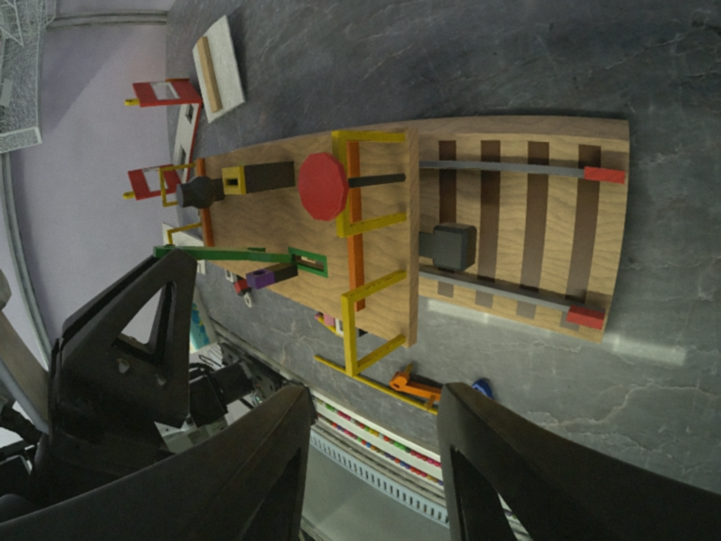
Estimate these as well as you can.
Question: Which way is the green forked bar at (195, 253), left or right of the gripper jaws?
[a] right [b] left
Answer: b

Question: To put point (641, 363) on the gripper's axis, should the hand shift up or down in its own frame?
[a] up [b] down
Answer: b

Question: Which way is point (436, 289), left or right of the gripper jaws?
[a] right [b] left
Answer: a

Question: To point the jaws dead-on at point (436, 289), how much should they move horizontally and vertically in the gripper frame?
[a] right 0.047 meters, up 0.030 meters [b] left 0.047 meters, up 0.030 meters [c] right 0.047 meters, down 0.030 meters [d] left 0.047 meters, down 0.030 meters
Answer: c

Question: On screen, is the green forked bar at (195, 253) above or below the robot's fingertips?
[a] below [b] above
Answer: b

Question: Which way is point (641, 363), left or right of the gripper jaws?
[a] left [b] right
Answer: b

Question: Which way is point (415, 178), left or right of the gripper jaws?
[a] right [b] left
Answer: a

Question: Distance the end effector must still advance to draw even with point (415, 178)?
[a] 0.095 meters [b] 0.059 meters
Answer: a

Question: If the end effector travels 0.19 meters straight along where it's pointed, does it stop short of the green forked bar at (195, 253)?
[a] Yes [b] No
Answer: b

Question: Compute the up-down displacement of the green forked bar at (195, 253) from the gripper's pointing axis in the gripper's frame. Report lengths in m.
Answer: up 0.012 meters

